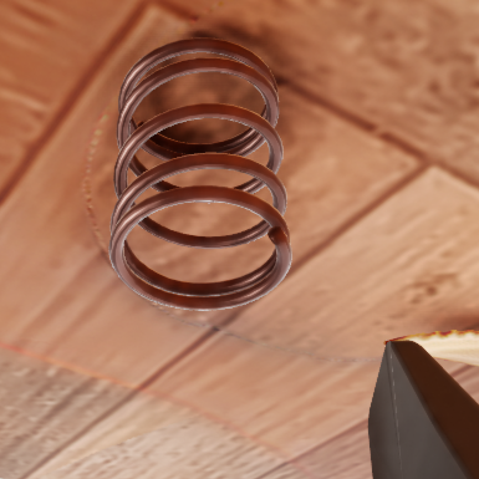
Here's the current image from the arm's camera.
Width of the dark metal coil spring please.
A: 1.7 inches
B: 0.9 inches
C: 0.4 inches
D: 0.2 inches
B
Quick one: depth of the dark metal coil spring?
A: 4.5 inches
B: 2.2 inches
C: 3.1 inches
A
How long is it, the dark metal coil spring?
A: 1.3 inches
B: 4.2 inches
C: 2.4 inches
A
